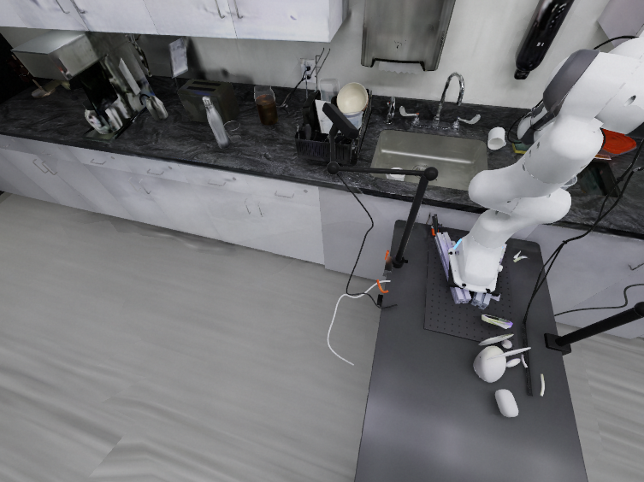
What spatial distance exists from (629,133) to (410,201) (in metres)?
0.746

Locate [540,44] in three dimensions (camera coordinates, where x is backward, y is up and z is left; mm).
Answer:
(-1079, 755, -836)

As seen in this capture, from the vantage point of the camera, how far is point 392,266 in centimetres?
115.9

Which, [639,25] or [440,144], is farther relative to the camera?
[440,144]

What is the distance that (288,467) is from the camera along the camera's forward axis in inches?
54.27

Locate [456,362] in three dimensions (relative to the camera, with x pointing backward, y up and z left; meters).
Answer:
(-0.936, -0.406, -0.447)

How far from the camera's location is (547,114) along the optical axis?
57.9 centimetres

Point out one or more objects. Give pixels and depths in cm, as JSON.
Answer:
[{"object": "silver bottle", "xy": [221, 132], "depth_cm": 140.6}]

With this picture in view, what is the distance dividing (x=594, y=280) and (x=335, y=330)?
4.374ft

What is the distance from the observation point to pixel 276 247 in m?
1.958

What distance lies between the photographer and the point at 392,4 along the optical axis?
1038mm

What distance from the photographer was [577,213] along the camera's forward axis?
44.12 inches

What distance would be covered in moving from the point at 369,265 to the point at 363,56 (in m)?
1.128

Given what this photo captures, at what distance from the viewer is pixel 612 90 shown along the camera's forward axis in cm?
49.5

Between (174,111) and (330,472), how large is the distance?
2.192 m

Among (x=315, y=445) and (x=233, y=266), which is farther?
(x=233, y=266)

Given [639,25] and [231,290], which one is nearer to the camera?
[639,25]

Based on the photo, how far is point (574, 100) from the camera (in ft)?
1.751
